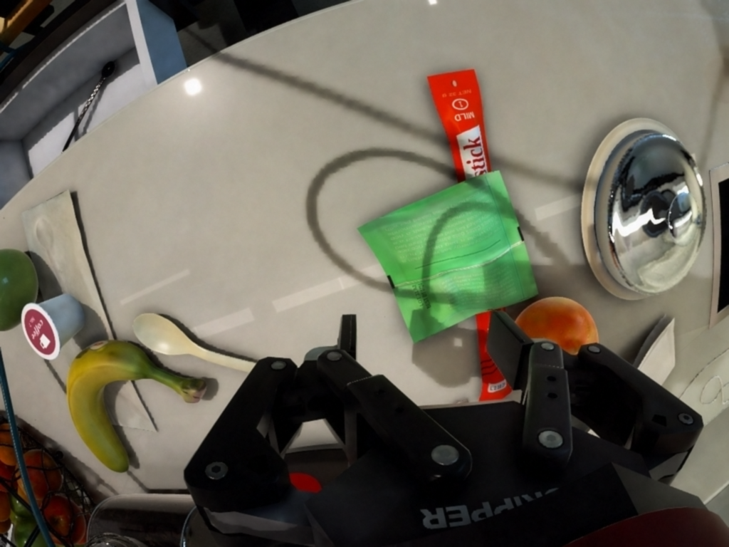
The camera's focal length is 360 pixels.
Quick one: depth of the red packet at (468, 121), in centimeters?
The estimated depth of the red packet at (468, 121) from the camera is 21.0 centimeters.

Find the distance between the blue cable at (34, 503) and the camera. Answer in centimeters.
The blue cable at (34, 503) has a depth from the camera of 17.7 centimeters.

How far is the red packet at (468, 121) to the blue cable at (34, 503), in centimeters?
Measured point to point, the red packet at (468, 121) and the blue cable at (34, 503) are 48.1 centimeters apart.

The silver lid at (667, 214): more than 40 centimeters from the lens or not? (yes/no)
No

Camera distance of the yellow banana at (101, 359), in centimeters?
From the viewpoint of this photo, the yellow banana at (101, 359) is 23.0 centimeters away.

What's the depth to the point at (710, 232), in centimeters?
From where the picture was taken, the point at (710, 232) is about 24.7 centimeters away.

Which has the lower depth value, the point at (239, 338) or the green packet at (465, 248)?
Checking the point at (239, 338) against the green packet at (465, 248), the one with less depth is the green packet at (465, 248).

Tell me the distance between the camera and the coffee pod at (37, 325). Answer in centimeters.
The coffee pod at (37, 325) appears at a camera distance of 20.1 centimeters.

